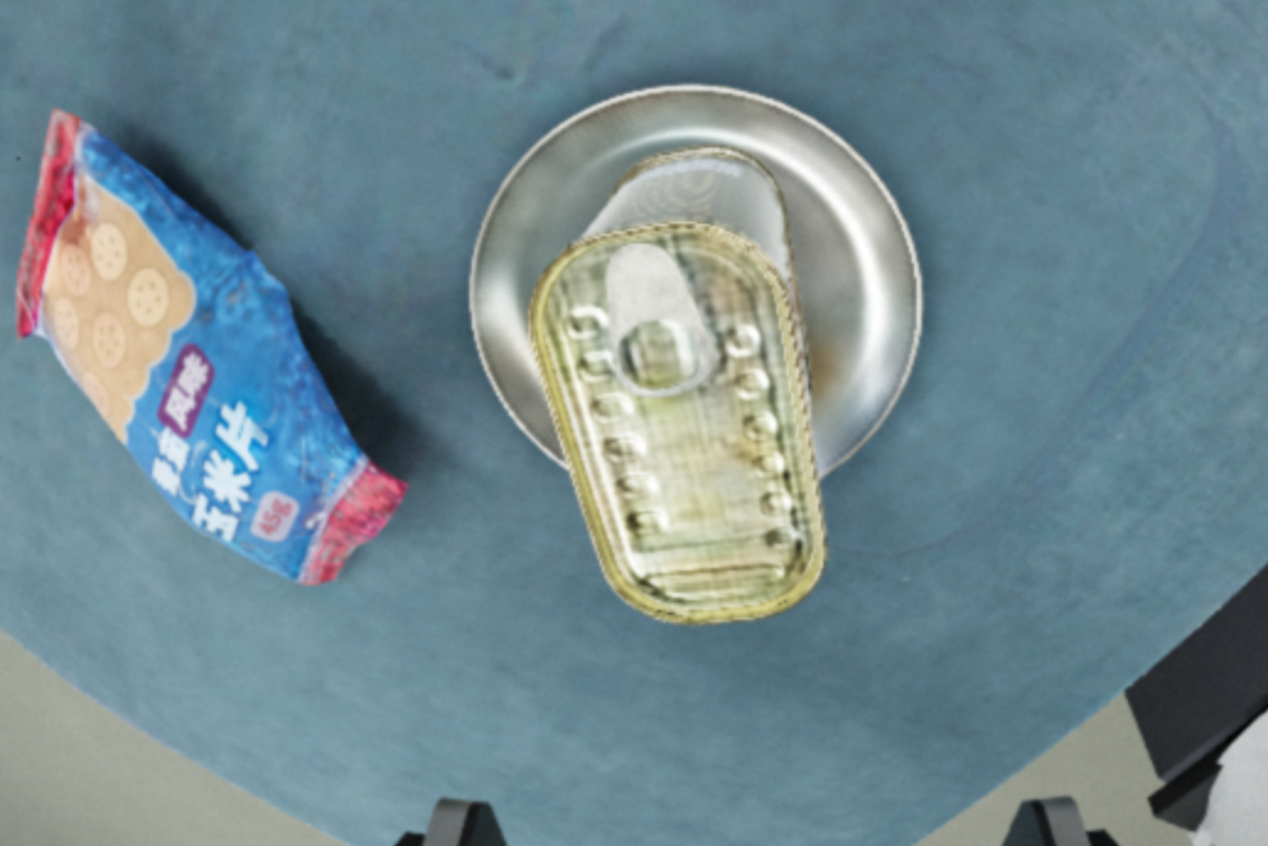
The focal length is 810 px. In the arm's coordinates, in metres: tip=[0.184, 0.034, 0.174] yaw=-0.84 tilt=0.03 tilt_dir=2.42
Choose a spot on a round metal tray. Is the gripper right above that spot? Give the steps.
Round metal tray: at (858, 330)
Going straight down, the gripper lands at: (762, 509)
Gap right in the image ≈ 0.029 m
Gap up in the image ≈ 0.009 m
Image right, in the arm's axes = (cos(yaw), sin(yaw)) = (cos(-0.84), sin(-0.84)) = (0.667, -0.745)
Image up, in the arm's axes = (-sin(yaw), cos(yaw)) = (0.745, 0.667)
Move = gap right · image right + gap up · image up = 0.029 · (0.667, -0.745) + 0.009 · (0.745, 0.667) = (0.026, -0.016) m
Target = tip + move = (0.184, 0.034) + (0.026, -0.016) = (0.210, 0.018) m
Distance to move = √(0.026² + (-0.016)²) = 0.031 m
Lined up (within 0.02 m)? 0.031 ≥ 0.02, so no
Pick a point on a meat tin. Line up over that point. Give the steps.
Meat tin: at (691, 377)
Going straight down, the gripper lands at: (762, 509)
Gap right in the image ≈ -0.015 m
Gap up in the image ≈ 0.034 m
Image right, in the arm's axes = (cos(yaw), sin(yaw)) = (cos(-0.84), sin(-0.84)) = (0.667, -0.745)
Image up, in the arm's axes = (-sin(yaw), cos(yaw)) = (0.745, 0.667)
Move = gap right · image right + gap up · image up = -0.015 · (0.667, -0.745) + 0.034 · (0.745, 0.667) = (0.015, 0.034) m
Target = tip + move = (0.184, 0.034) + (0.015, 0.034) = (0.199, 0.068) m
Distance to move = √(0.015² + 0.034²) = 0.037 m
Lined up before moving (within 0.02 m)? 0.037 ≥ 0.02, so no
